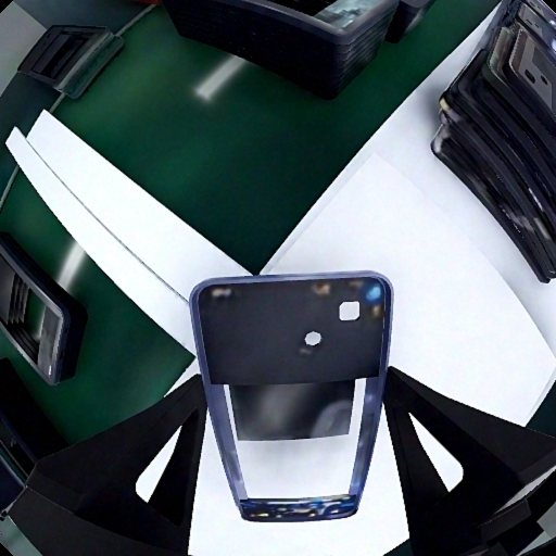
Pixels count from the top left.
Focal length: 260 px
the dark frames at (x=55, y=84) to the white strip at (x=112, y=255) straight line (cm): 20
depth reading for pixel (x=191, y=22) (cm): 13
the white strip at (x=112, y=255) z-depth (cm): 16
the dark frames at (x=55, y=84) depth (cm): 14
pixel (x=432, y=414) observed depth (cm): 6
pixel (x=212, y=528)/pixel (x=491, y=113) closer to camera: pixel (x=491, y=113)
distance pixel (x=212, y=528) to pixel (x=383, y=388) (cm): 25
